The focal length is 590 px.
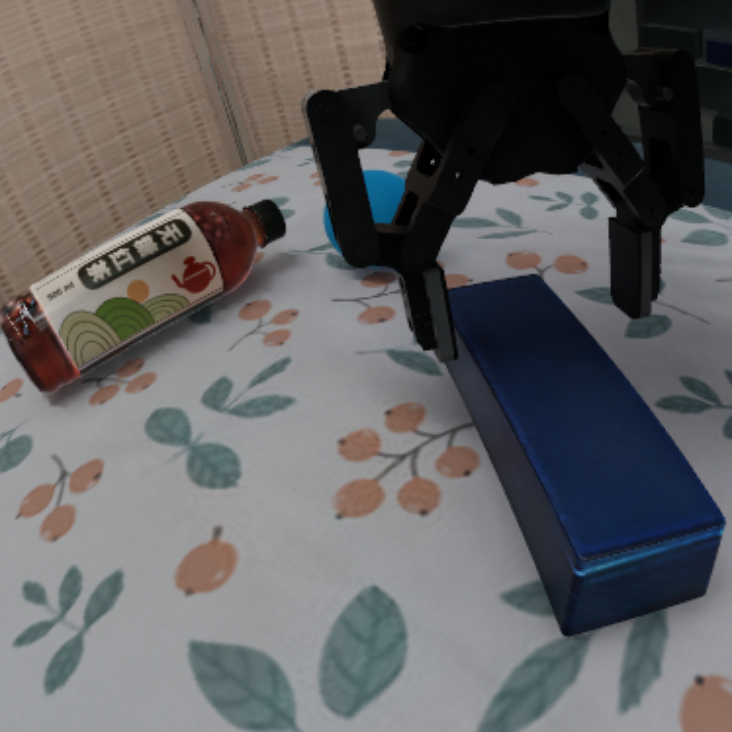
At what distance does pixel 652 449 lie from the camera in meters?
0.172

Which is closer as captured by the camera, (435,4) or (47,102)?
(435,4)

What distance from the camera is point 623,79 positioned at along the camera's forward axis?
0.174 metres

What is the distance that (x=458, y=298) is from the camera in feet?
0.855

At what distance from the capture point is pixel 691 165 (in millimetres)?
189

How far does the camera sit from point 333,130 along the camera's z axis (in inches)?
6.71

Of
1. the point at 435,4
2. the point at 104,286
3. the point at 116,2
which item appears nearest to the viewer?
the point at 435,4

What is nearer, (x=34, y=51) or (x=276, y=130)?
(x=34, y=51)

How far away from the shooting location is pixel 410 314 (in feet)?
0.694

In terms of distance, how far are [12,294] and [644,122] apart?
73.6 centimetres

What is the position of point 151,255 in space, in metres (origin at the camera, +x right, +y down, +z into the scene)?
(-0.123, -0.069, 0.329)

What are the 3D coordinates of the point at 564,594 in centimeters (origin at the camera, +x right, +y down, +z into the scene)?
(6.0, 6.4, 15.7)

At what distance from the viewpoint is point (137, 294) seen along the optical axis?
325mm

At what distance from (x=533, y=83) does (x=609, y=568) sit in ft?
0.487

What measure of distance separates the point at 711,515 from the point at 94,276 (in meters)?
0.320

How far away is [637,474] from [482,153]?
0.108 metres

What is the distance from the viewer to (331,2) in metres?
0.707
